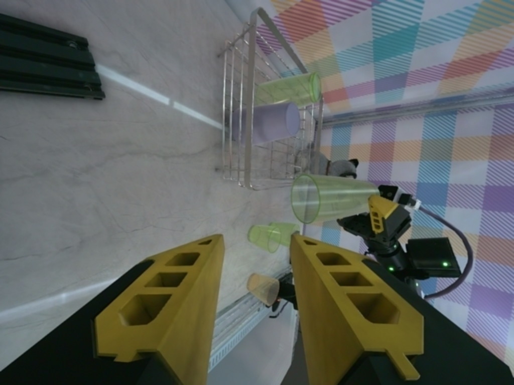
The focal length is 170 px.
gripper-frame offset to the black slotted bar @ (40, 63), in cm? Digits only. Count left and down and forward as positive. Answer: +21.2, -9.9, +14.0
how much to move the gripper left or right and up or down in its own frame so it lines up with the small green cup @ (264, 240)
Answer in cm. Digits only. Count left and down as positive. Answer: -2.3, +26.7
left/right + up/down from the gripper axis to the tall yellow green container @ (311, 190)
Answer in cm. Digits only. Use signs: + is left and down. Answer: -10.7, +9.0
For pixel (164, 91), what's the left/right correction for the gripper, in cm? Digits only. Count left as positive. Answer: +15.0
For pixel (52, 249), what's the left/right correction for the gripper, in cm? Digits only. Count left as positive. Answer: +23.9
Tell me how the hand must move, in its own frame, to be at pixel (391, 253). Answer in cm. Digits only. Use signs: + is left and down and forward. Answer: -27.6, +20.9, +16.6
